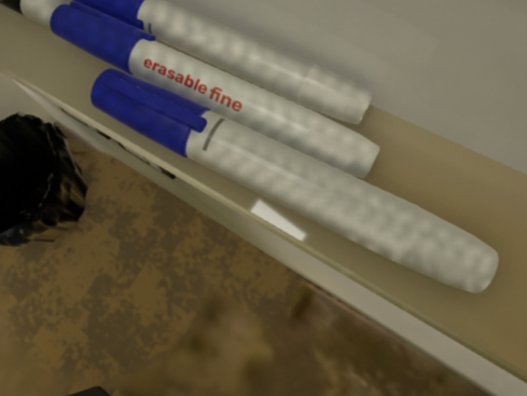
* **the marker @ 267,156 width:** 1.8 cm.
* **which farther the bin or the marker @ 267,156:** The bin.
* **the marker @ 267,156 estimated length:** 9.3 cm.
